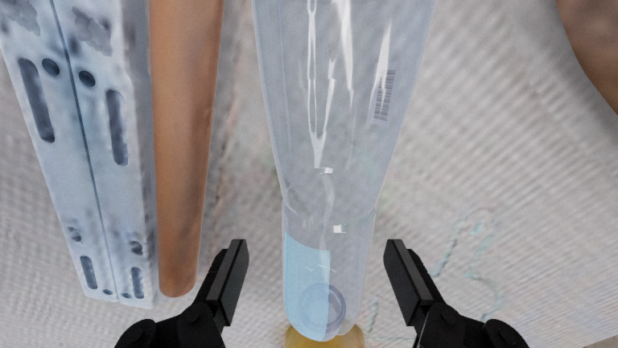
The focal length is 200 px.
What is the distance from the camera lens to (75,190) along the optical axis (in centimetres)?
13.6

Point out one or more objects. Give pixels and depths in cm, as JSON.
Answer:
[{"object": "clear water bottle", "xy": [364, 93], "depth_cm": 6.3}, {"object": "brown wooden stick", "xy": [195, 60], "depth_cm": 9.1}]

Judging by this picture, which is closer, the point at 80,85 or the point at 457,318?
the point at 457,318

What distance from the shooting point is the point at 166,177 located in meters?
0.12

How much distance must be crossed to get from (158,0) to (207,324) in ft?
0.42

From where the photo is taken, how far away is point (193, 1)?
0.263ft

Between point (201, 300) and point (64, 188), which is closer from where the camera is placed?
point (201, 300)

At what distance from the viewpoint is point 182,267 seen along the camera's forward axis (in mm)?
155

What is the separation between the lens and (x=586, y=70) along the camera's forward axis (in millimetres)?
111

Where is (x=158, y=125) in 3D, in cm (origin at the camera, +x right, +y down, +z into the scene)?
(-7.6, -2.5, 10.2)

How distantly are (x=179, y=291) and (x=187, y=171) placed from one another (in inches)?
4.61

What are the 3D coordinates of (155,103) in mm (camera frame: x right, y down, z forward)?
(-74, -34, 98)

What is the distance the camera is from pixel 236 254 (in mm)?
108

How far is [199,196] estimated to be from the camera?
133 millimetres

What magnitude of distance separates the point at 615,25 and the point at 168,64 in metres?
0.19

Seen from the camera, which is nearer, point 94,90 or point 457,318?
point 457,318

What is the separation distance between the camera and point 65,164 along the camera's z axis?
5.00 inches

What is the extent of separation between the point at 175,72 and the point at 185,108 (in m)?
0.02
